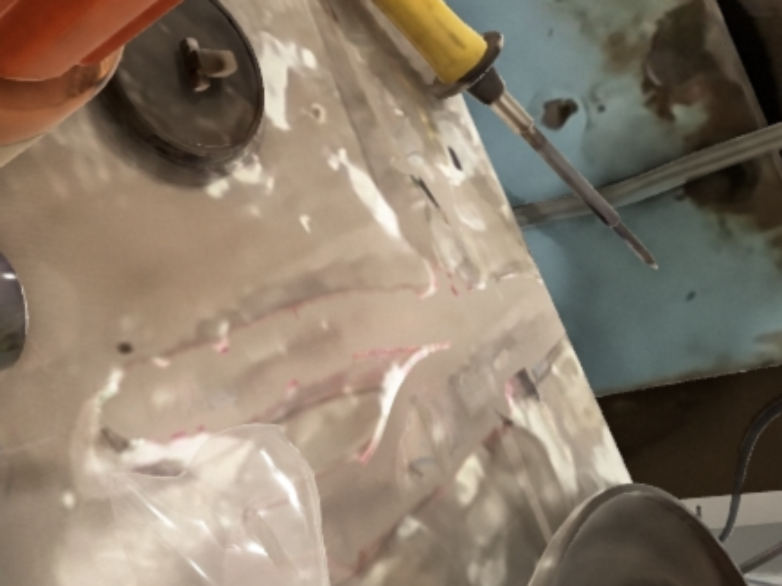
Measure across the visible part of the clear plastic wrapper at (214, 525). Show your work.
True span ≈ 4.1 cm
Endpoints: (120, 537), (319, 513)
Span in pixels = √((319 − 120)² + (537 − 513)²) = 200 px
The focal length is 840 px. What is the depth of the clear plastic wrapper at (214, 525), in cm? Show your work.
Distance from the camera = focal length × true span / span in pixels = 840 × 4.1 / 200 = 17.2 cm
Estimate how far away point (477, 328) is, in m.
0.284
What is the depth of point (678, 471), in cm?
44.5
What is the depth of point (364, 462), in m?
0.220
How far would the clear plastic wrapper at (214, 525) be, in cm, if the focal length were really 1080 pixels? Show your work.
Distance from the camera = focal length × true span / span in pixels = 1080 × 4.1 / 200 = 22.1 cm
